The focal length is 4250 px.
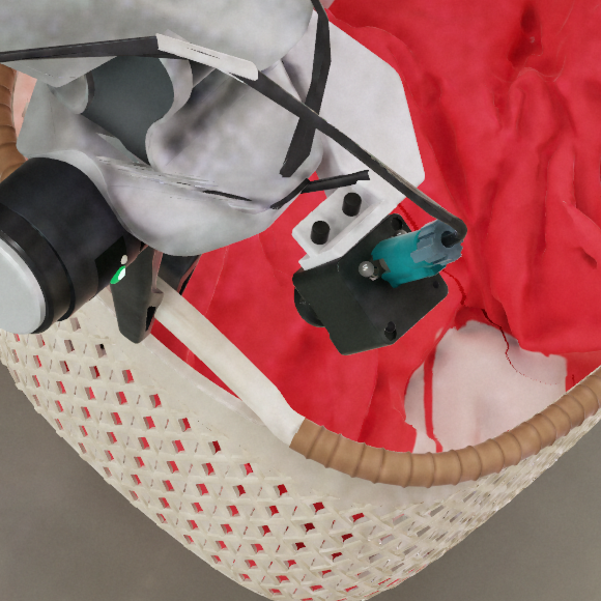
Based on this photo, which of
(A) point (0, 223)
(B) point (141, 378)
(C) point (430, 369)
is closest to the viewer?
(A) point (0, 223)

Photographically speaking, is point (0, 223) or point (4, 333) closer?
point (0, 223)

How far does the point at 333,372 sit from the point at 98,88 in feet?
0.804

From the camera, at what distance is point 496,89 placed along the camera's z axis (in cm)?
150.8

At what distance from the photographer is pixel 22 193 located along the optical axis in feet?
4.009

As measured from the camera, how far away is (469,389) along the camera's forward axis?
4.908 feet

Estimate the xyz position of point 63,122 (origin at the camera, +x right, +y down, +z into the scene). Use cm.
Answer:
(-6.9, -5.2, 124.0)

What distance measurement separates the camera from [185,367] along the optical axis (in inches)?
53.62

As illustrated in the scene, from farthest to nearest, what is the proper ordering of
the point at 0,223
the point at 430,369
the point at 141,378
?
1. the point at 430,369
2. the point at 141,378
3. the point at 0,223

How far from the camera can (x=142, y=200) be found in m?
1.228

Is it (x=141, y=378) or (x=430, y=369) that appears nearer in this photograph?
(x=141, y=378)

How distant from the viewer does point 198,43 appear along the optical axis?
118.6 centimetres

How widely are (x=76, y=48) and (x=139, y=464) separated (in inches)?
12.86

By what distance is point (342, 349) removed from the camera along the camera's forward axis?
4.103 feet

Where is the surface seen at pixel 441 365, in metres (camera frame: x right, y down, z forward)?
(0.050, 0.023, 1.503)

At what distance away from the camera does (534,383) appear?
4.913ft

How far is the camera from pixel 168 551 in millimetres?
1576

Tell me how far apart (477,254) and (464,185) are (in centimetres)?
2.5

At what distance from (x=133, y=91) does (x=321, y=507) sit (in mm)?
246

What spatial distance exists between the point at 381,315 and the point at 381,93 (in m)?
0.072

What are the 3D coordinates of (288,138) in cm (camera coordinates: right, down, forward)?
(-0.3, -4.8, 125.1)

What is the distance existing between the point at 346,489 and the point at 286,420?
1.76 inches
